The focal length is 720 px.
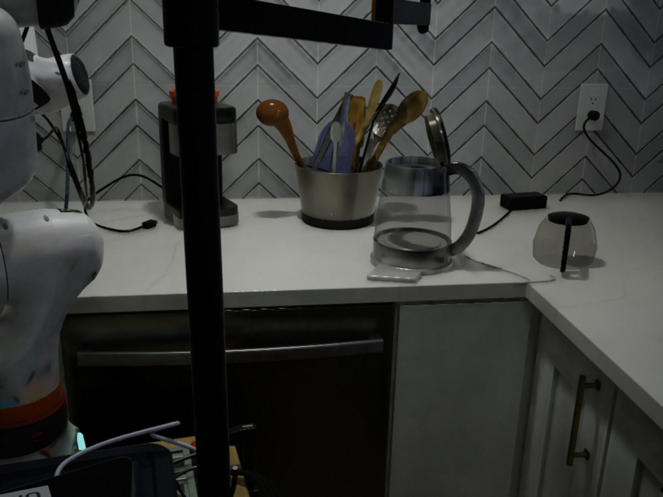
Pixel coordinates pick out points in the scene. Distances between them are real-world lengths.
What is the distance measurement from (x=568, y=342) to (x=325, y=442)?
507 mm

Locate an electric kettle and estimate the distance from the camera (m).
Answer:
(407, 226), 1.342 m

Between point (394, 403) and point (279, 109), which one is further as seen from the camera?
point (279, 109)

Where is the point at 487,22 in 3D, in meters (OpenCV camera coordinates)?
(0.395, -0.572, 1.814)

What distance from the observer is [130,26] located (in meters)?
1.697

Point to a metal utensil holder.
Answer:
(342, 198)

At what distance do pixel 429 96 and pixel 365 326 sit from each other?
30.04 inches

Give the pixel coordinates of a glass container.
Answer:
[562, 236]

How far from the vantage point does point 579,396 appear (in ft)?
3.858

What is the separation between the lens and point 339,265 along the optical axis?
55.55 inches

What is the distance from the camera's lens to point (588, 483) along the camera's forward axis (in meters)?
1.222

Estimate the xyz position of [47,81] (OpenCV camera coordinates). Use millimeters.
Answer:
(-462, -272, 1164)

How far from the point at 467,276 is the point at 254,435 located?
1.712ft

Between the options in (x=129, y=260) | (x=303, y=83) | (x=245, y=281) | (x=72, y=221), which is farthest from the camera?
(x=303, y=83)

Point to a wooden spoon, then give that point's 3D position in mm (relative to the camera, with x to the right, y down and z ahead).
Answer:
[270, 109], at (-131, -303, 1552)

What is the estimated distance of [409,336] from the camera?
4.513ft

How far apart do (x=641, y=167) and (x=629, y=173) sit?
0.128 ft

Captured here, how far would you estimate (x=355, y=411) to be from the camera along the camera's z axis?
55.46 inches

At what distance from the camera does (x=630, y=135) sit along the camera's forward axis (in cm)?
196.9

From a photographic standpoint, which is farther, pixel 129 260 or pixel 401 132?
pixel 401 132

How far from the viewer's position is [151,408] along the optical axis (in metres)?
1.343
